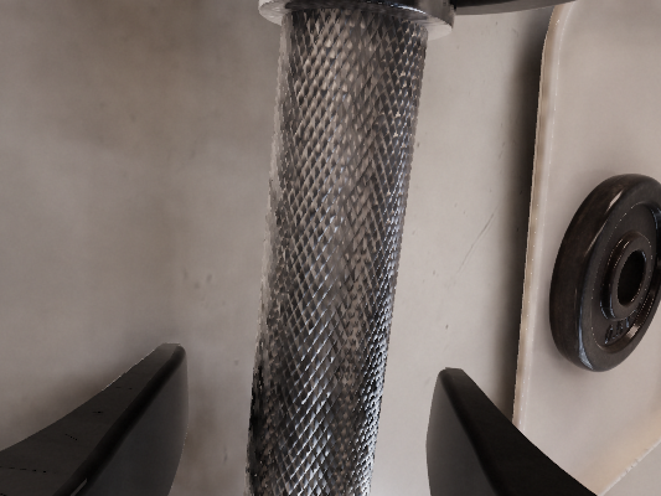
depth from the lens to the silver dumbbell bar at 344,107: Approx. 8.9 cm
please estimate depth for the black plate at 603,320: Approx. 26.3 cm
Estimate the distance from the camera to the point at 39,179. Approx. 11.5 cm
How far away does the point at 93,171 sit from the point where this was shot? Approx. 12.1 cm
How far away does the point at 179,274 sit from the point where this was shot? Approx. 13.9 cm
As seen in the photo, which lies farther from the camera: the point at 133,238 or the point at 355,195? The point at 133,238
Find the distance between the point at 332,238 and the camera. Approx. 9.2 cm
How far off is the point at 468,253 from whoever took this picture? Approx. 21.1 cm
